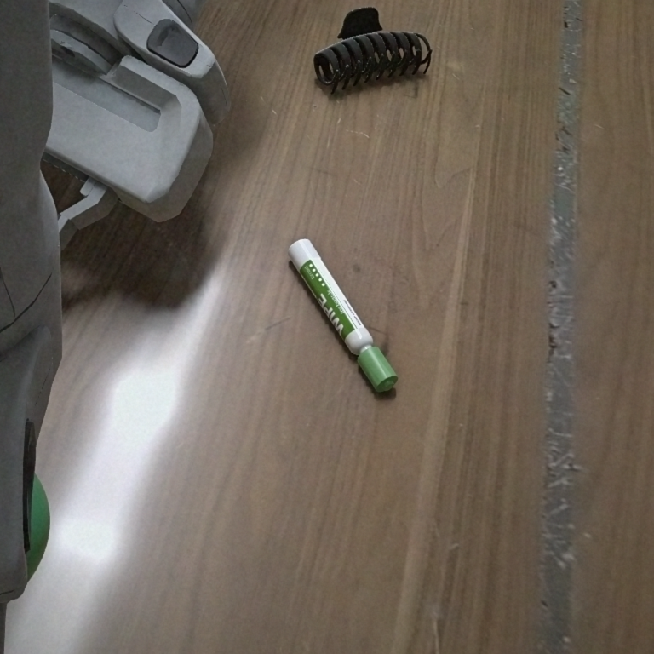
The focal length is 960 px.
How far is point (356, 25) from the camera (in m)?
0.806
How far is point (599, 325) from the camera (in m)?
0.688
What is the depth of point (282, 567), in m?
0.524
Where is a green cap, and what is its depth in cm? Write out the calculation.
Location: (381, 367)
Endpoints: (364, 350), (390, 389)
Size in the image = sqrt((390 - 364)^2 + (389 - 350)^2) = 47 px
Actual size ≈ 3.0 cm
Distance = focal length * actual size / size in the image = 960 * 3.0 / 47 = 61.3 cm
